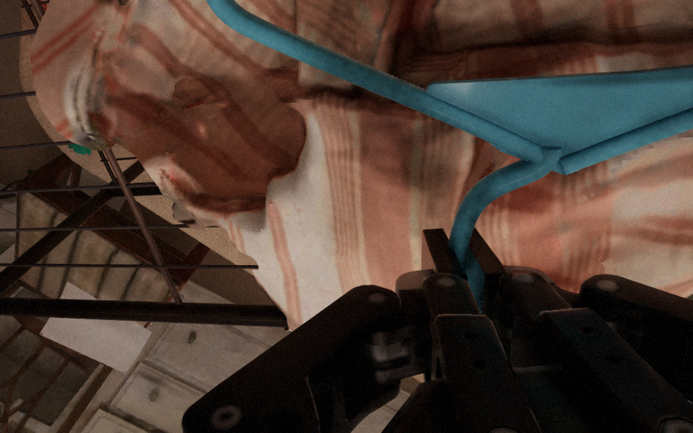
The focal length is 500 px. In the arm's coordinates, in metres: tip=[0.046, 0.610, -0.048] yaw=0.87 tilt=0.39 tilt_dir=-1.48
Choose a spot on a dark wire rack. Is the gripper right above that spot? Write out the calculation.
Dark wire rack: pixel (202, 310)
Where the gripper would land: (455, 199)
Offset right in the image ≈ -0.155 m
Offset up in the image ≈ -0.129 m
Image right, in the arm's axes = (cos(yaw), sin(yaw)) = (cos(0.87), sin(0.87)) = (0.645, 0.764)
Image up, in the arm's axes = (-sin(yaw), cos(yaw)) = (-0.764, 0.645)
Move = offset right * image right + offset up * image up = -0.155 * (0.645, 0.764) + (-0.129) * (-0.764, 0.645) = (-0.001, -0.202) m
New position = tip + move = (0.046, 0.610) + (-0.001, -0.202) = (0.045, 0.408) m
Length of the move = sqrt((-0.001)^2 + (-0.202)^2) = 0.202 m
Lined up (within 0.02 m)? 0.202 >= 0.02, so no
